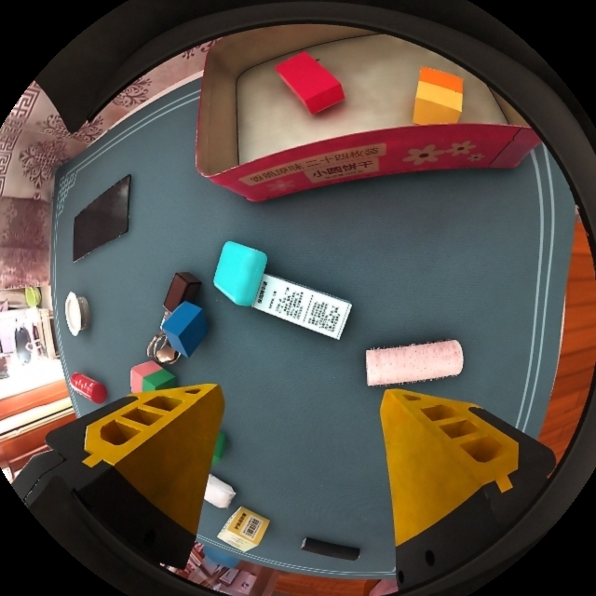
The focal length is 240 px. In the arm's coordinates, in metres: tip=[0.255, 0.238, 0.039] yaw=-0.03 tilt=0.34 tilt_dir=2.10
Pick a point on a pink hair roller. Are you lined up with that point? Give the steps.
Pink hair roller: pixel (424, 355)
Spot straight below the gripper: (327, 342)
Error right in the picture ≈ 0.070 m
Error up in the picture ≈ 0.000 m
Picture right, in the arm's axes = (cos(yaw), sin(yaw)) = (cos(-0.03), sin(-0.03)) = (1.000, -0.030)
Picture up, in the arm's axes = (-sin(yaw), cos(yaw)) = (0.030, 1.000)
Move = error right × picture right + error up × picture up = 0.070 × (1.000, -0.030) + 0.000 × (0.030, 1.000) = (0.070, -0.002) m
Goal = tip + move = (0.255, 0.238) + (0.070, -0.002) = (0.325, 0.236) m
Distance to move = √(0.070² + (-0.002)²) = 0.070 m
Lined up (within 0.02 m)? 0.070 ≥ 0.02, so no
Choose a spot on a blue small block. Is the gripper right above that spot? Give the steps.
Blue small block: pixel (180, 330)
Spot straight below the gripper: (327, 342)
Error right in the picture ≈ -0.106 m
Error up in the picture ≈ 0.010 m
Picture right, in the arm's axes = (cos(yaw), sin(yaw)) = (cos(-0.03), sin(-0.03)) = (1.000, -0.030)
Picture up, in the arm's axes = (-sin(yaw), cos(yaw)) = (0.030, 1.000)
Move = error right × picture right + error up × picture up = -0.106 × (1.000, -0.030) + 0.010 × (0.030, 1.000) = (-0.106, 0.013) m
Goal = tip + move = (0.255, 0.238) + (-0.106, 0.013) = (0.149, 0.251) m
Distance to move = √((-0.106)² + 0.013²) = 0.107 m
Lined up (within 0.02 m)? 0.107 ≥ 0.02, so no
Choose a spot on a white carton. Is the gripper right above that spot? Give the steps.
White carton: pixel (306, 303)
Spot straight below the gripper: (327, 342)
Error right in the picture ≈ -0.012 m
Error up in the picture ≈ 0.033 m
Picture right, in the arm's axes = (cos(yaw), sin(yaw)) = (cos(-0.03), sin(-0.03)) = (1.000, -0.030)
Picture up, in the arm's axes = (-sin(yaw), cos(yaw)) = (0.030, 1.000)
Move = error right × picture right + error up × picture up = -0.012 × (1.000, -0.030) + 0.033 × (0.030, 1.000) = (-0.011, 0.033) m
Goal = tip + move = (0.255, 0.238) + (-0.011, 0.033) = (0.244, 0.271) m
Distance to move = √((-0.011)² + 0.033²) = 0.035 m
Lined up (within 0.02 m)? 0.035 ≥ 0.02, so no
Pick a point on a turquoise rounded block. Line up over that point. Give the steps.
Turquoise rounded block: pixel (238, 283)
Spot straight below the gripper: (327, 342)
Error right in the picture ≈ -0.055 m
Error up in the picture ≈ 0.045 m
Picture right, in the arm's axes = (cos(yaw), sin(yaw)) = (cos(-0.03), sin(-0.03)) = (1.000, -0.030)
Picture up, in the arm's axes = (-sin(yaw), cos(yaw)) = (0.030, 1.000)
Move = error right × picture right + error up × picture up = -0.055 × (1.000, -0.030) + 0.045 × (0.030, 1.000) = (-0.054, 0.047) m
Goal = tip + move = (0.255, 0.238) + (-0.054, 0.047) = (0.201, 0.285) m
Distance to move = √((-0.054)² + 0.047²) = 0.072 m
Lined up already (within 0.02 m)? 0.072 ≥ 0.02, so no
